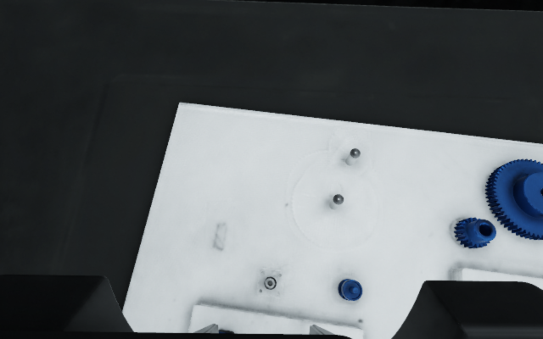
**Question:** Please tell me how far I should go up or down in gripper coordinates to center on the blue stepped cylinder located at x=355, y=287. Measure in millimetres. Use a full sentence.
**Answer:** The gripper's vertical error to the blue stepped cylinder located at x=355, y=287, expressed in its own frame, is 18 mm down.

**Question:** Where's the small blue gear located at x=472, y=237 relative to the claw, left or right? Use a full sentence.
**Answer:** The lateral correction needed for the small blue gear located at x=472, y=237 is to the right.

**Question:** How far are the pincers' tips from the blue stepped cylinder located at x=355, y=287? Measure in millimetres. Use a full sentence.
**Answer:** The distance from the fingertips to the blue stepped cylinder located at x=355, y=287 is 78 mm.

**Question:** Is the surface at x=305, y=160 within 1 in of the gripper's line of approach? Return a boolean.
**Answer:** False

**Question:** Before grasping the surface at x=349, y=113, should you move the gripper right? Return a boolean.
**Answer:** True

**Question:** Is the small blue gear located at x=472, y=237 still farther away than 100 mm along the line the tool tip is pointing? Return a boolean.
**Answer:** False

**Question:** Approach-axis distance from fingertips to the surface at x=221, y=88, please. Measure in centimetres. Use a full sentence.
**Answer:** In the gripper's forward direction, the gap from the tips to the surface at x=221, y=88 measures 18.6 cm.

